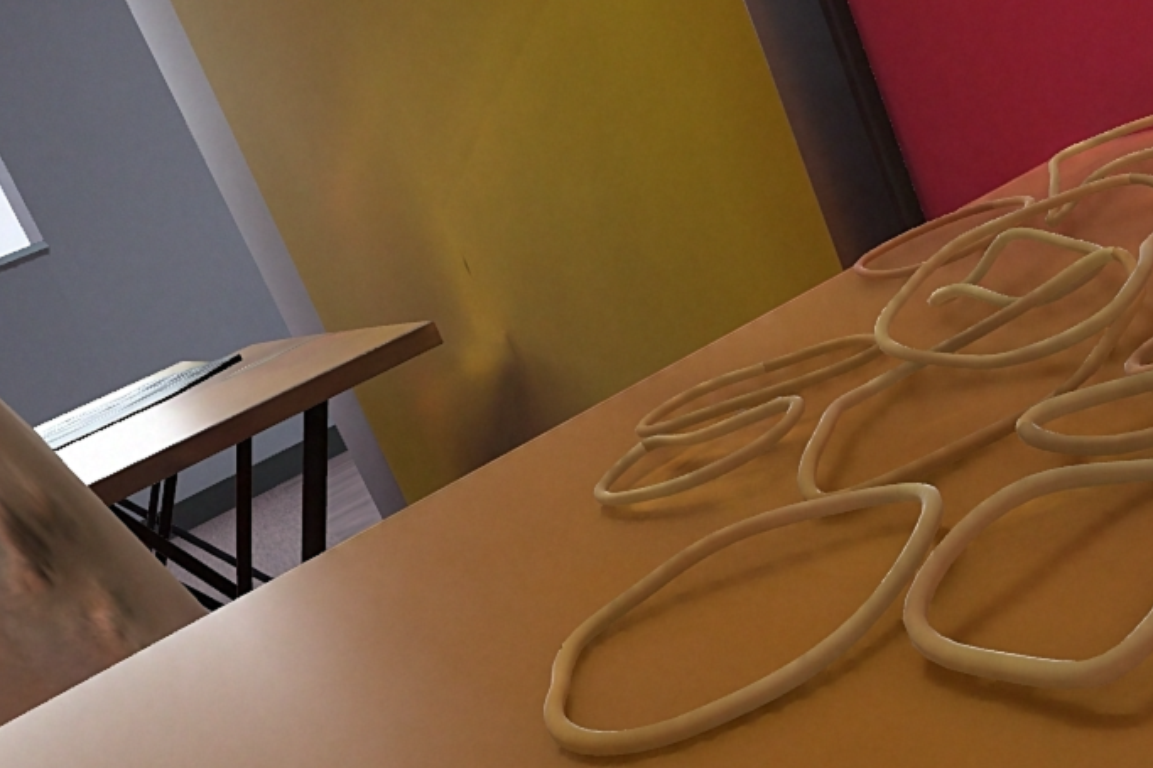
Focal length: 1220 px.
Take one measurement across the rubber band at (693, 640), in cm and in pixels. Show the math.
True size ≈ 3.8 cm
Opposite edges: (543, 716), (943, 516)
Apparent size = √((943 - 543)² + (716 - 516)²) = 447 px
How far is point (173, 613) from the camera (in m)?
0.32
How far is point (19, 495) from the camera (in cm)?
30.0
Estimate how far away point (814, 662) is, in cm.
9.3
